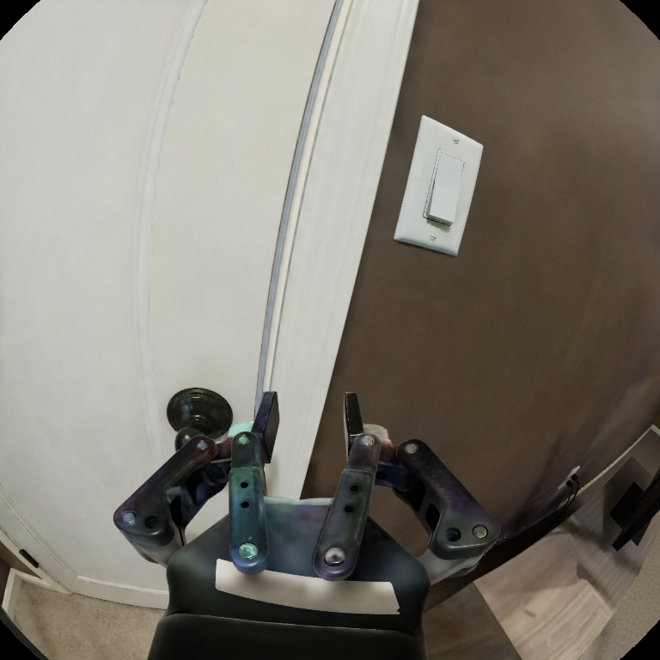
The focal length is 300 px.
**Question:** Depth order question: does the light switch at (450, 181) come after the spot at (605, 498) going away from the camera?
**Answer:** No

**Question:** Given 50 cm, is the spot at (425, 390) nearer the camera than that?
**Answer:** Yes

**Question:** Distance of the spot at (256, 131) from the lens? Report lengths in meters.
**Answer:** That's 0.187 m.

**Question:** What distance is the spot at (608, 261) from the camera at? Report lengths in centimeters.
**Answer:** It's roughly 36.8 cm from the lens.

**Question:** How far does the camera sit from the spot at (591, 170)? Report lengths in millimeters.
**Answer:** The camera is 278 mm from the spot at (591, 170).

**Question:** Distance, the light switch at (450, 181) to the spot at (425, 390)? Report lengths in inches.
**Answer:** About 9.3 in.

